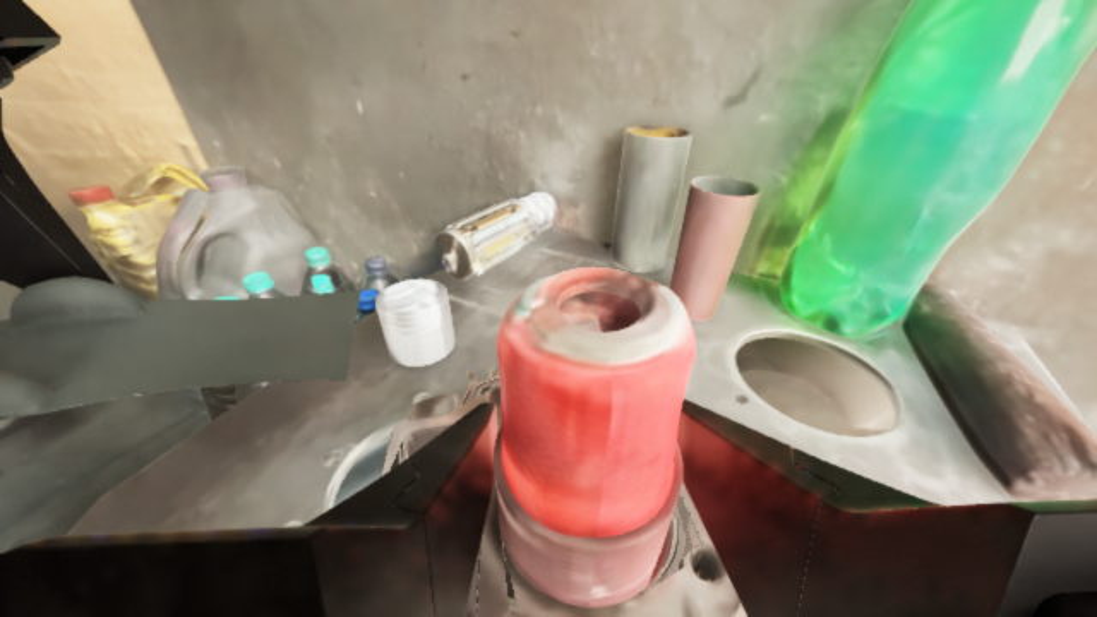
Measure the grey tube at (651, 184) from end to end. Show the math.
Real span: about 12.8 cm
Edge pixels: (641, 272), (659, 125)
Span in the image = sqrt((659 - 641)^2 + (272 - 125)^2) = 148 px
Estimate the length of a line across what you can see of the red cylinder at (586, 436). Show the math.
Real span: about 3.7 cm
Edge pixels: (497, 434), (676, 439)
Span in the image = sqrt((676 - 497)^2 + (439 - 434)^2) = 179 px
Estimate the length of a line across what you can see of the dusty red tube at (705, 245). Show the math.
Real span: about 4.0 cm
Edge pixels: (680, 236), (735, 256)
Span in the image = sqrt((735 - 680)^2 + (256 - 236)^2) = 59 px
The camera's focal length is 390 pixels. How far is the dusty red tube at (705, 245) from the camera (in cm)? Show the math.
Distance = focal length * real span / span in the image = 390 * 4.0 / 59 = 26.4 cm
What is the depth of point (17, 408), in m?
0.101
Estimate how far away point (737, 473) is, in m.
0.074
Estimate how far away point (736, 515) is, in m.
0.075
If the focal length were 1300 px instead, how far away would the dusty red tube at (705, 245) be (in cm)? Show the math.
Distance = focal length * real span / span in the image = 1300 * 4.0 / 59 = 88.1 cm
